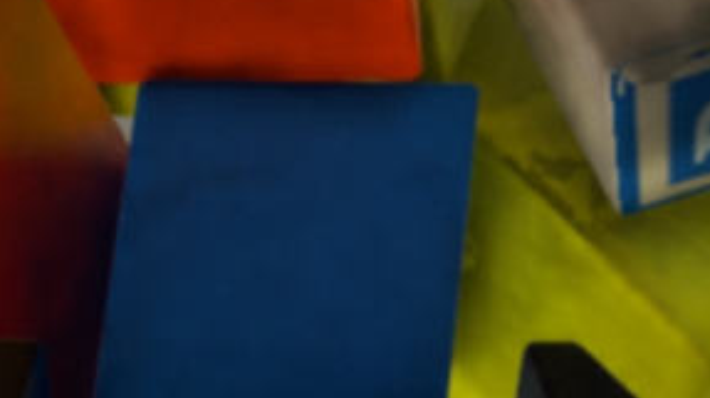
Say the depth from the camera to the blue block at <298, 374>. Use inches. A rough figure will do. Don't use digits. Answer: five inches
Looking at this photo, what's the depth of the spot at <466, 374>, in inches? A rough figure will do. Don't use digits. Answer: six inches
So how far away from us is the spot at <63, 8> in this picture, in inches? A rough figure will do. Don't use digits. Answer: four inches
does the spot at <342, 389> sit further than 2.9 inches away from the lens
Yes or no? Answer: yes
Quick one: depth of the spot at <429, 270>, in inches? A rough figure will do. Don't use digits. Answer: five inches
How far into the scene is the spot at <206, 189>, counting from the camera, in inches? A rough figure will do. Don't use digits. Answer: five inches
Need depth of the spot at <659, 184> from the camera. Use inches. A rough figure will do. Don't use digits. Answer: five inches
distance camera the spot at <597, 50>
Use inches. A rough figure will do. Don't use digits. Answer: four inches
